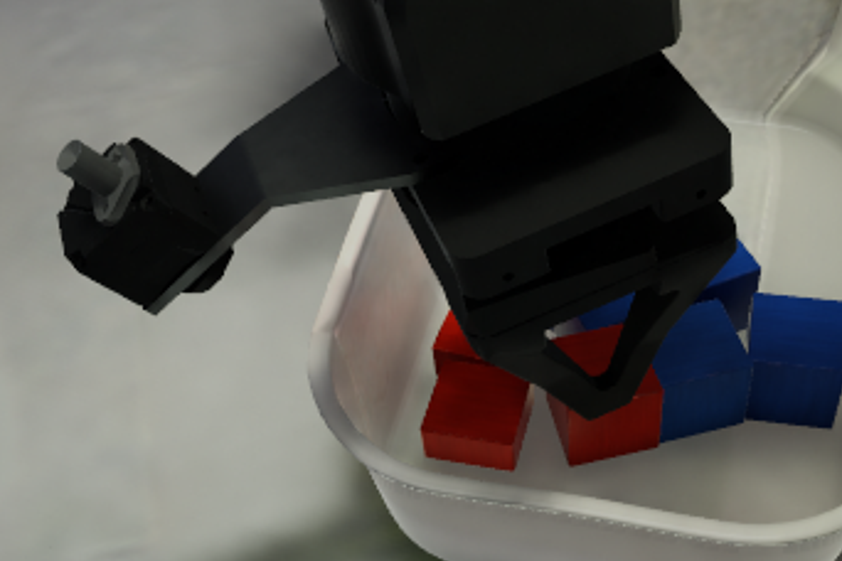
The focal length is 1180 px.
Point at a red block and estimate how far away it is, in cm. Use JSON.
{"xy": [481, 404], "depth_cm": 39.2}
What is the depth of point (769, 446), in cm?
39.5
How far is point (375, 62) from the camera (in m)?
0.238
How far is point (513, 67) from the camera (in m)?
0.227
